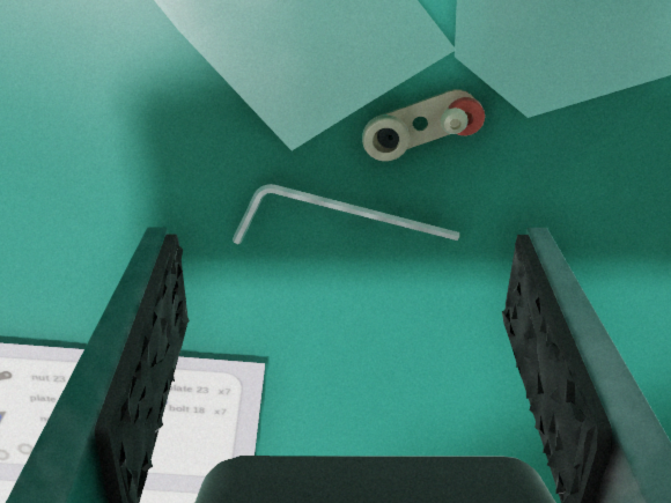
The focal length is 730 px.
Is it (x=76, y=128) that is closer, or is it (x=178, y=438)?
(x=76, y=128)

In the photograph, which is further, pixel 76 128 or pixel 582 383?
pixel 76 128

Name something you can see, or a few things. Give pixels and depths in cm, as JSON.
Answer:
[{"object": "silver hex key", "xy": [277, 189], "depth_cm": 16.0}, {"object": "pale translucent sheet", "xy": [363, 31], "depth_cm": 14.1}]

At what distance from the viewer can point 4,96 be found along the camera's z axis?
0.150 m

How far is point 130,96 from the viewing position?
0.151 m

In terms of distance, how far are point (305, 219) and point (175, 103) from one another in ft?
0.128

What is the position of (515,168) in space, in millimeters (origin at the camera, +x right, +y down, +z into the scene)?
(40, -18, 160)

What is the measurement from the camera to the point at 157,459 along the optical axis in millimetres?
207

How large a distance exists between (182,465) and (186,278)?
6.3 cm

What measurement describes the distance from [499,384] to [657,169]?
0.228ft

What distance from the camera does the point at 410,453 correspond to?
210 mm

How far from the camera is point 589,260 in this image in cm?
17.4

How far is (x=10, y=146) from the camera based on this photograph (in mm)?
157

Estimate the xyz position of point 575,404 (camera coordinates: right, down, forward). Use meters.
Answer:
(0.036, 0.023, 0.110)

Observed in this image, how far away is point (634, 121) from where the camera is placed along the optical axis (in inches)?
6.08

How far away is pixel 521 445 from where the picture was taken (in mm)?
208

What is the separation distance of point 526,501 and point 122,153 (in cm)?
13.2

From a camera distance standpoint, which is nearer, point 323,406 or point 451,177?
point 451,177
